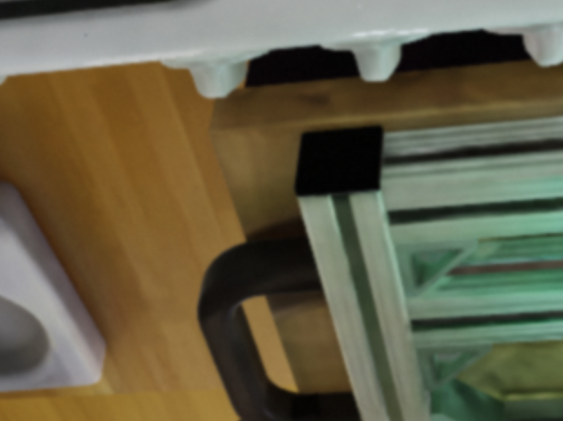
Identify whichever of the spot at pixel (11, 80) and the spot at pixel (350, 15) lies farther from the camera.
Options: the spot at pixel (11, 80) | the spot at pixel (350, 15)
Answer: the spot at pixel (11, 80)
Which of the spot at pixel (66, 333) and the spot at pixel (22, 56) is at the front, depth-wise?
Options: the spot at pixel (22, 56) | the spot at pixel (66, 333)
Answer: the spot at pixel (22, 56)
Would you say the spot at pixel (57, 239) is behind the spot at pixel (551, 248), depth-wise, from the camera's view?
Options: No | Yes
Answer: Yes
